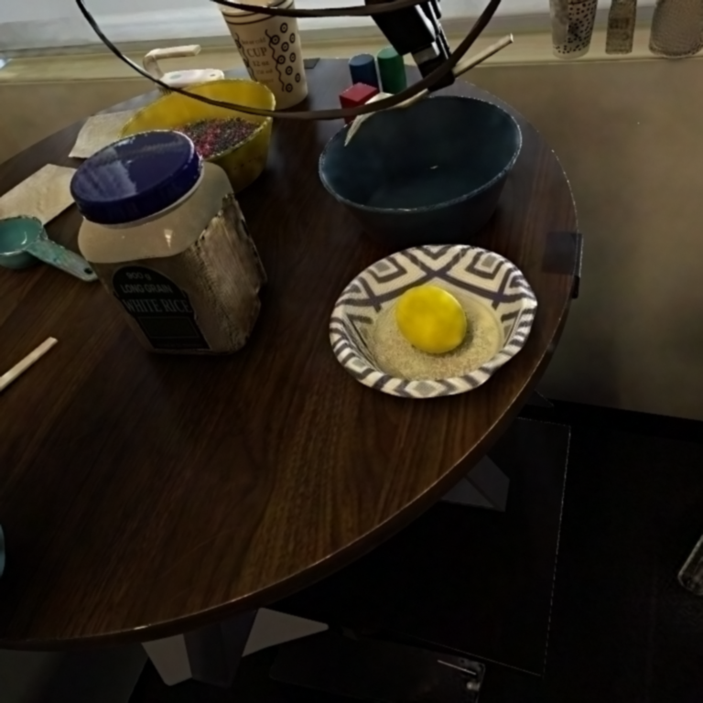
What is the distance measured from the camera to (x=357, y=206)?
0.52 metres

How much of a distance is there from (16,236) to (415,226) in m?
0.45

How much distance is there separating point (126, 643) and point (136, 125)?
0.54 meters

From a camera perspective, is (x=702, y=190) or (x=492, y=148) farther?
(x=702, y=190)

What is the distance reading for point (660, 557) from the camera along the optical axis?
1.38 metres

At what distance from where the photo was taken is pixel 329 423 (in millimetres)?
465

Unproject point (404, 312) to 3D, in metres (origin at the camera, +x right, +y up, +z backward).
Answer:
(0.038, 0.028, -0.465)

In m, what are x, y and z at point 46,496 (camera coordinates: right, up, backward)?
(-0.225, -0.107, -0.474)

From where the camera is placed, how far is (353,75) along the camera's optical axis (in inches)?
28.02

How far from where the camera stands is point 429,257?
1.683ft

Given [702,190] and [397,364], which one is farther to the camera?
[702,190]

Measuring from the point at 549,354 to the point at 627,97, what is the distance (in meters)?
0.84

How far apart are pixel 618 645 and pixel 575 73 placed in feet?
3.59

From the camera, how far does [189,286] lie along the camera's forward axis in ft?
1.54

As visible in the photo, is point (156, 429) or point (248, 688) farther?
point (248, 688)

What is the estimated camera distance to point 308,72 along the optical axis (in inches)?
33.57

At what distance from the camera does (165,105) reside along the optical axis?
734mm
